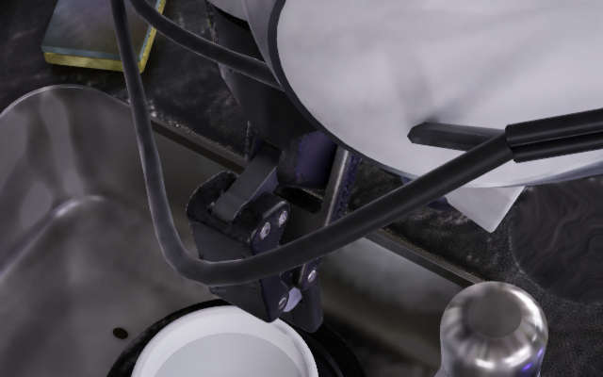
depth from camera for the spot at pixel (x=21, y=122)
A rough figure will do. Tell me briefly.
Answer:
Approximately 100 cm.
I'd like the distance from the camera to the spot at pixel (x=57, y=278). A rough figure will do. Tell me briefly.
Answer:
Depth: 107 cm.
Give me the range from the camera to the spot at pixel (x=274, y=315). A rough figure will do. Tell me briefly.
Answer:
I'd estimate 52 cm.
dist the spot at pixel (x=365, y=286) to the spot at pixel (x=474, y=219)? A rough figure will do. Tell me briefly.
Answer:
55 cm
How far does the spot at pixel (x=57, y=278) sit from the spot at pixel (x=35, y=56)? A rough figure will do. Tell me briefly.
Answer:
roughly 17 cm
